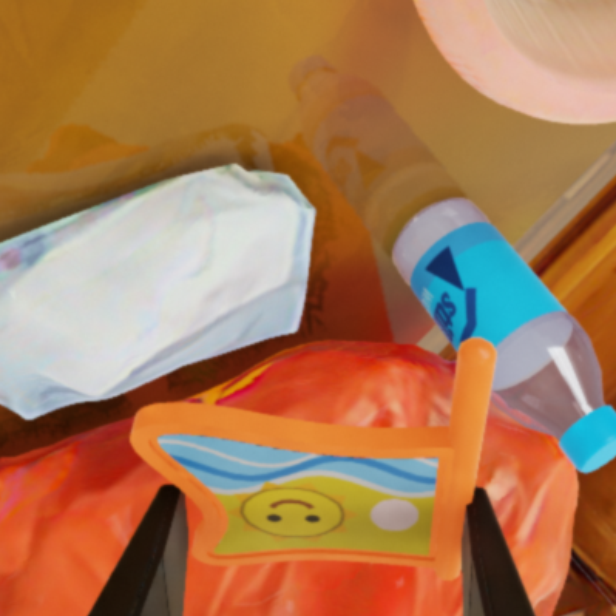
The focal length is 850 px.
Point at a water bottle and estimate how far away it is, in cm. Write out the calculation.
Pixel: (491, 306)
Edges: (421, 209), (578, 420)
Span in pixels = sqrt((578 - 421)**2 + (420 - 209)**2) = 263 px
True span ~ 13.5 cm
Distance = focal length * true span / span in pixels = 850 * 13.5 / 263 = 43.6 cm
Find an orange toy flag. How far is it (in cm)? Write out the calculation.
Pixel: (419, 505)
Edges: (129, 438), (478, 460)
Span in pixels = sqrt((478 - 129)**2 + (460 - 438)**2) = 350 px
True span ~ 4.6 cm
Distance = focal length * true span / span in pixels = 850 * 4.6 / 350 = 11.2 cm
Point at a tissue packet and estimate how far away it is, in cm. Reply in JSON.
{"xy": [50, 332], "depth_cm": 32.9}
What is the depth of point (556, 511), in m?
0.461
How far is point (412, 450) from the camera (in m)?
0.111
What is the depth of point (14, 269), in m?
0.317
